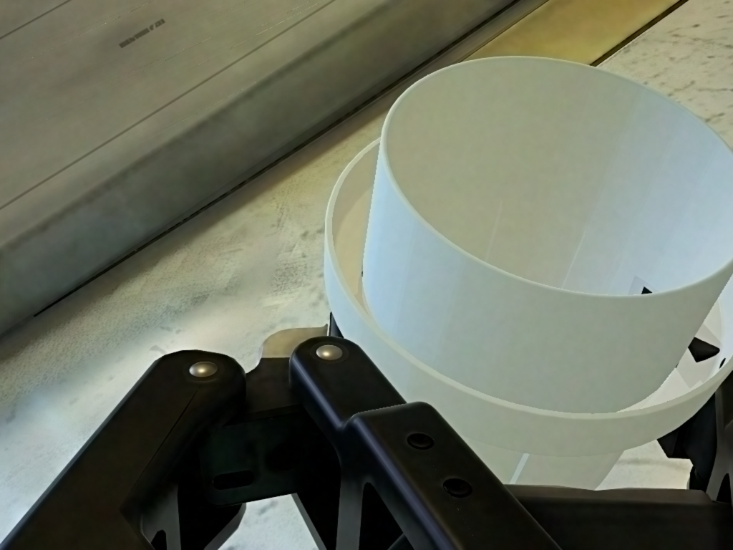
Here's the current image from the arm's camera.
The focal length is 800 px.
**Question:** quick q: pixel (726, 511) under 4 cm from the cam? Write 1 for yes and 0 for no.
**Answer:** 0

**Question:** What's the z-distance of pixel (384, 470) from the camera? Give it in cm. Just the number.
**Answer:** 9.1

**Question:** Report the point-to-point distance between pixel (170, 541) and pixel (471, 493). Give it in cm. Just the number.
**Answer:** 3.9

**Question:** Between pixel (16, 204) and pixel (269, 385), how far is it? Give it in cm. Just the number.
**Answer:** 36.4

**Question:** What's the distance from my viewpoint to pixel (16, 204)? Give it in cm. Just the number.
**Answer:** 43.5

**Question:** Checking: how far is pixel (471, 493) from my camera right now? Give it in cm. Just the number.
**Answer:** 8.6

**Question:** Work out whether pixel (269, 385) or pixel (170, 541) is the more distant one.
**Answer:** pixel (269, 385)

**Question:** Would you say pixel (217, 448) lies more than 6 cm from where the camera is? Write 1 for yes and 0 for no.
**Answer:** 1

